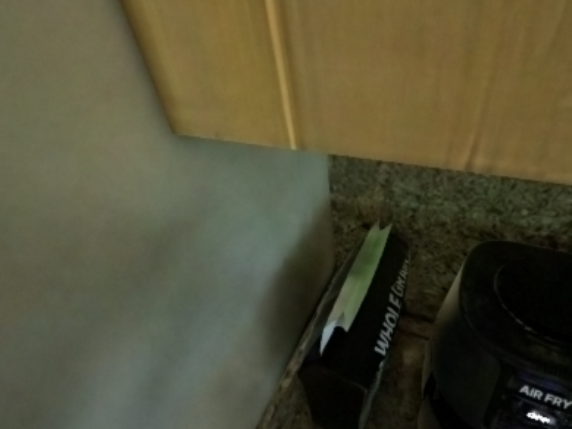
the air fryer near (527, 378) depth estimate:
13 inches.
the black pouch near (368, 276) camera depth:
18 inches.
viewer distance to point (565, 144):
6 inches.
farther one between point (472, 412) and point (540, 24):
Point (472, 412).
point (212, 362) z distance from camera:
16 inches.
